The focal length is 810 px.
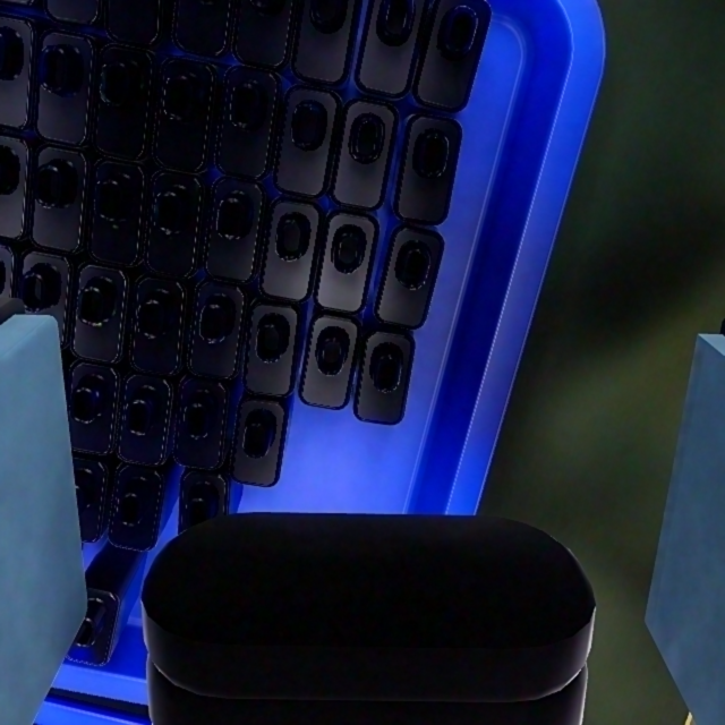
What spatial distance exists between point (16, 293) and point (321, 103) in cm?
15.2

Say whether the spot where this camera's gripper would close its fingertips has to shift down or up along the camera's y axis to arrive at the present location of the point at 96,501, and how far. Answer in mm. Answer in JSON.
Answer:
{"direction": "down", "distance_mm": 53}

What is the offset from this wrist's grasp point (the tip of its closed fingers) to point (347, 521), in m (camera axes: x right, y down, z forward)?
(-0.002, 0.006, 0.011)

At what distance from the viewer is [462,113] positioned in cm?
37.6

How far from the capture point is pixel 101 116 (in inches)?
12.72

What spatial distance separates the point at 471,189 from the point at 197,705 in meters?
0.345

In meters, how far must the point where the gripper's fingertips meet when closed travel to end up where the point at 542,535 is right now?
0.020

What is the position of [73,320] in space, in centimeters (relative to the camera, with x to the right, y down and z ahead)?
(-12.4, -1.8, 34.8)

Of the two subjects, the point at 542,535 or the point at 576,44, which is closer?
the point at 542,535

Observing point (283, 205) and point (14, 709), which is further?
point (283, 205)

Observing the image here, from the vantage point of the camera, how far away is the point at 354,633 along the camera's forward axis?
64mm

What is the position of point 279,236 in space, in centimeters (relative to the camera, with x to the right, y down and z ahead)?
(-3.3, -5.0, 32.3)

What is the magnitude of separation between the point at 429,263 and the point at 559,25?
0.116 metres

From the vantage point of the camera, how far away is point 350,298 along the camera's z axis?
0.344m

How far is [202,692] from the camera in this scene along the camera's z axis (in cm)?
6.6

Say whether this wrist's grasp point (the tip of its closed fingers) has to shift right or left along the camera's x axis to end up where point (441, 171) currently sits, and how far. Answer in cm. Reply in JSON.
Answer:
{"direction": "right", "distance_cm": 3.0}

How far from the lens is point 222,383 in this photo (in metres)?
0.356

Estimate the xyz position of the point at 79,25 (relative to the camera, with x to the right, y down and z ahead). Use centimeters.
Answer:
(-10.9, -13.1, 31.5)

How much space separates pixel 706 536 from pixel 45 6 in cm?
32.6

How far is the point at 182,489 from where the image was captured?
1.213ft

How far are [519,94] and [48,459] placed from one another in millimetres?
350

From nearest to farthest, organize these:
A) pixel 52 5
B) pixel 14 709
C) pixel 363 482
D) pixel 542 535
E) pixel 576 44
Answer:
pixel 14 709, pixel 542 535, pixel 52 5, pixel 576 44, pixel 363 482

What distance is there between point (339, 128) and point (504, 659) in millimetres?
288

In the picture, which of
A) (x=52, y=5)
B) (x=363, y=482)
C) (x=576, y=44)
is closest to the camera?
(x=52, y=5)

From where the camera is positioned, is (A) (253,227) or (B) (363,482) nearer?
(A) (253,227)

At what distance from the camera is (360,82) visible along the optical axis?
1.047 ft

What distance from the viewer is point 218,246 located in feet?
1.108
